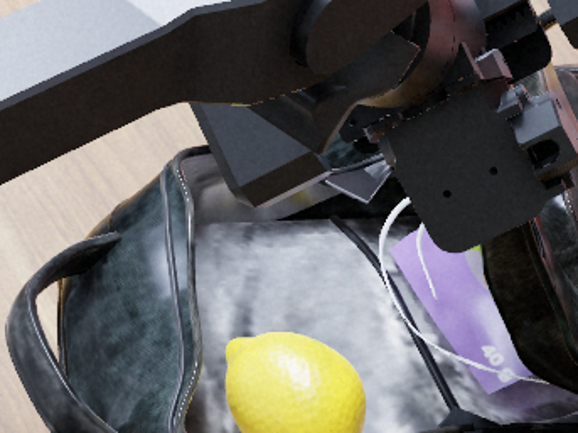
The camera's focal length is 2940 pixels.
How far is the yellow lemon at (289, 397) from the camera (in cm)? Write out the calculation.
Actual size: about 6.4 cm
Edges: (230, 414), (360, 377)
Apparent size = sqrt((360 - 230)^2 + (414 - 377)^2) = 135 px
Distance from the camera = focal length * actual size / apparent size = 2940 * 6.4 / 135 = 139.4 cm
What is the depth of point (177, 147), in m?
1.69
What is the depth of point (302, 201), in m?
1.60
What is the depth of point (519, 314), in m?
1.29
